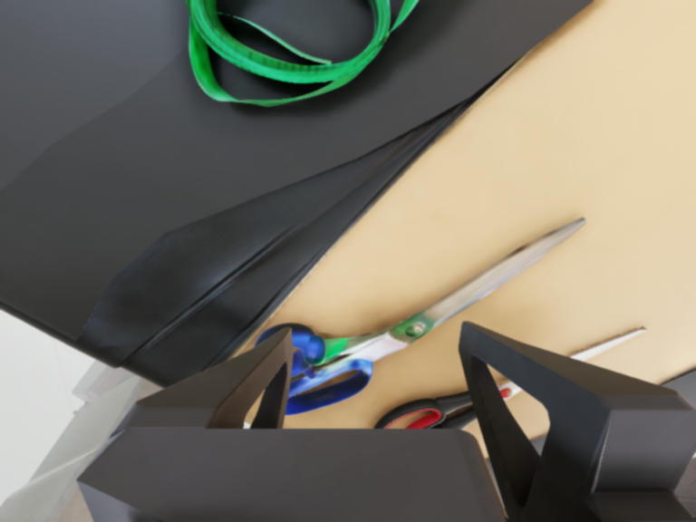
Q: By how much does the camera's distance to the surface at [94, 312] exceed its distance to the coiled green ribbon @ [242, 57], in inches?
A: approximately 3.7 inches
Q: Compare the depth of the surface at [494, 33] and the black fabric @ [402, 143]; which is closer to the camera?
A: the surface at [494, 33]
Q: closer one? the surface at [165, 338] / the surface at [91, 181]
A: the surface at [91, 181]
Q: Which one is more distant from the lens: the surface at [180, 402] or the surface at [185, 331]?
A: the surface at [185, 331]
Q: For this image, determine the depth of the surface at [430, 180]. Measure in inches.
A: approximately 8.0 inches
